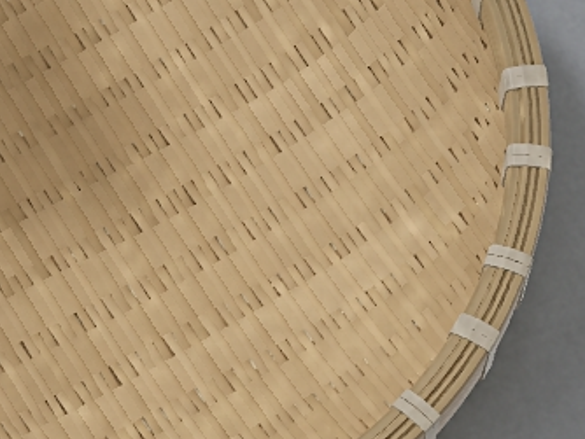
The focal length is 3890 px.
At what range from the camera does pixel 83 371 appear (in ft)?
3.785

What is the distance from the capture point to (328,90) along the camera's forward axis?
1190 millimetres

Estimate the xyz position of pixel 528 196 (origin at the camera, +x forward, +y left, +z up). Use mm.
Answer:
(1107, -67, 6)

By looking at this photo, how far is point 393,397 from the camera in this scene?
113.0 cm

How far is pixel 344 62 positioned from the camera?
119.2 cm

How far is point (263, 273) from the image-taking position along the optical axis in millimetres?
1169

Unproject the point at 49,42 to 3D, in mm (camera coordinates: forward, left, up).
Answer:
(1200, 75, 55)

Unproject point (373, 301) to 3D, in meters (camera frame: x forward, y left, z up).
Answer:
(1.160, -0.024, -0.025)

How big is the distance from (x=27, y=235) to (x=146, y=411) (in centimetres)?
6.9

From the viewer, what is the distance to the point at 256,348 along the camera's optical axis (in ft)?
3.798

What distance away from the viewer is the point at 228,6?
120.3 cm

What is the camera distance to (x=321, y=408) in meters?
1.139

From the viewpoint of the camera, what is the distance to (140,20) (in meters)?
1.203
